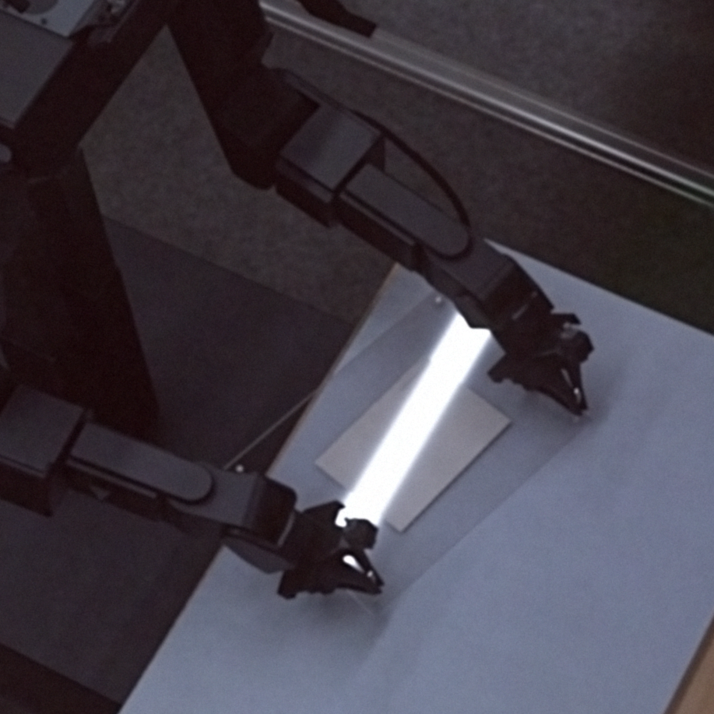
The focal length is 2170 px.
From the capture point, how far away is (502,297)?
2.303 meters

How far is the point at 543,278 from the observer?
2.512 metres

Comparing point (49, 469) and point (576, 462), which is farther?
point (576, 462)

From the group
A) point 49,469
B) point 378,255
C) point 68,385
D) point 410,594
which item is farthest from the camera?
point 378,255

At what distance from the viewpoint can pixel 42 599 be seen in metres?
2.720

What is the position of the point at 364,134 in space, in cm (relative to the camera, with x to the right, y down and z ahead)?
(0.8, -24.2, 235.9)

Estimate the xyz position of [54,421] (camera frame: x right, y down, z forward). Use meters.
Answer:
(-0.308, 0.066, 2.205)

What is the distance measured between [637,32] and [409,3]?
0.367 m

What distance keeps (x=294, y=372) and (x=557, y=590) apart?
2.192ft

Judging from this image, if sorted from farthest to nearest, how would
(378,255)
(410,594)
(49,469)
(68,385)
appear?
(378,255), (68,385), (410,594), (49,469)

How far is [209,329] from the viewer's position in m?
2.907

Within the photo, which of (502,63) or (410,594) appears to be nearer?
(410,594)

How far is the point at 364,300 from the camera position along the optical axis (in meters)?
3.211

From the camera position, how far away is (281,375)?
286.4 cm

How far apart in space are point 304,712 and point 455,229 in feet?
1.754

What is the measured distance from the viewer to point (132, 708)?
227.2 centimetres

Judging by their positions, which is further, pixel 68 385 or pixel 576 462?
pixel 68 385

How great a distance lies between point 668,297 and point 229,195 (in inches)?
27.02

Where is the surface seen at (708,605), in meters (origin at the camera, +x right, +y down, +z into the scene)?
(0.374, 0.264, 2.294)

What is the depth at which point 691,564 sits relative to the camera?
231.9cm

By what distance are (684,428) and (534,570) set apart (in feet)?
0.790

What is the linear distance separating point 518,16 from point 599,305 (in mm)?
1087

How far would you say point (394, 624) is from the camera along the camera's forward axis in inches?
90.70
